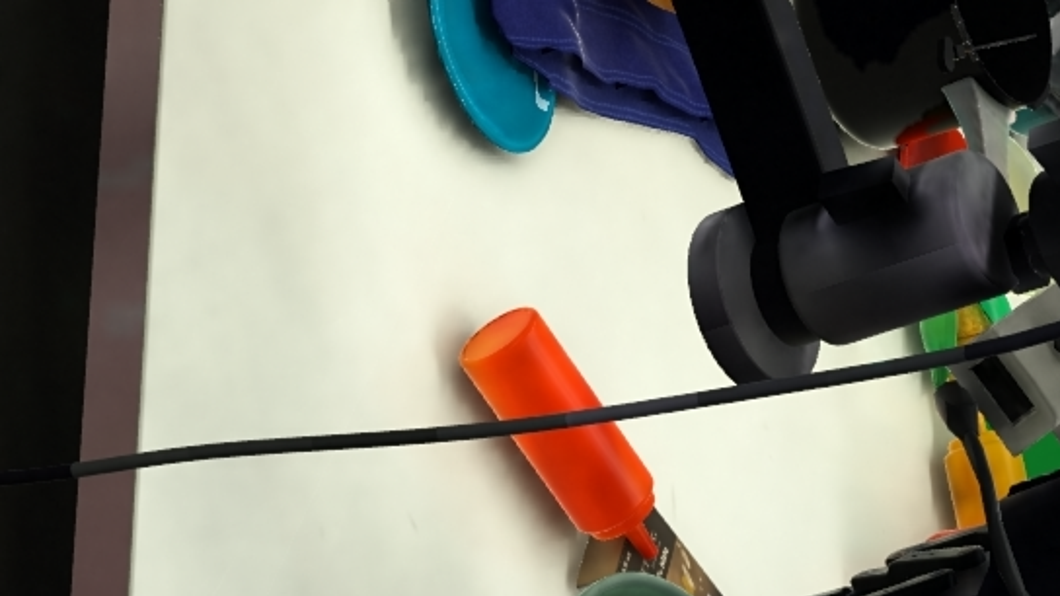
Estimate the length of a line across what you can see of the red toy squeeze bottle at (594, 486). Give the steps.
Real size ~ 3.6 cm
Edges: (563, 509), (639, 455)
Size in pixels = sqrt((639 - 563)**2 + (509 - 455)**2) = 93 px
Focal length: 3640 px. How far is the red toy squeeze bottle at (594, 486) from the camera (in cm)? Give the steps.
Depth = focal length * real size / size in pixels = 3640 * 3.6 / 93 = 140.9 cm
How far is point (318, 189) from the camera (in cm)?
134.6
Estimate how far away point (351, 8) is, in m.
1.393
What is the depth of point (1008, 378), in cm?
112.5
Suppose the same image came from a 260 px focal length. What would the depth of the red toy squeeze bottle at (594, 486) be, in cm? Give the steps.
Depth = focal length * real size / size in pixels = 260 * 3.6 / 93 = 10.1 cm
